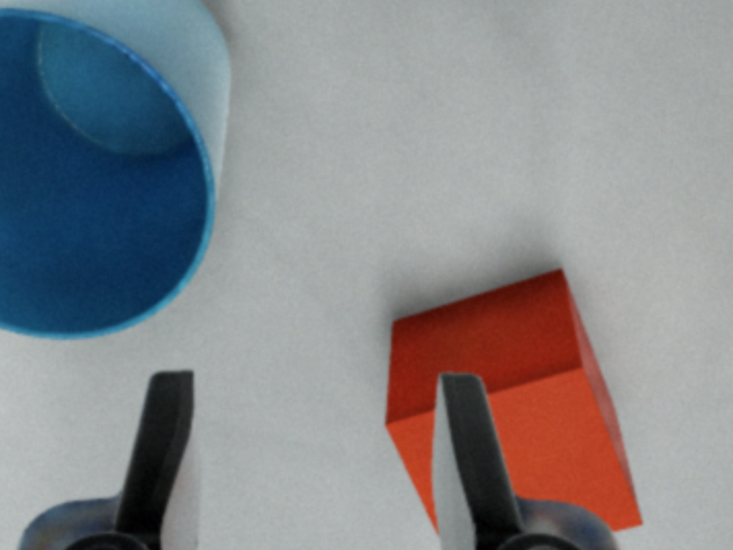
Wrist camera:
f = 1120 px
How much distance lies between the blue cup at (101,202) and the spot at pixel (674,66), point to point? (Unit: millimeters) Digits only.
158

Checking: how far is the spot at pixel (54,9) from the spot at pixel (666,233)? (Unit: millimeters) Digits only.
187

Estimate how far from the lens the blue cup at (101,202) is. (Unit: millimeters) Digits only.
297

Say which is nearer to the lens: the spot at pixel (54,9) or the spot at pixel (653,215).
spot at pixel (54,9)

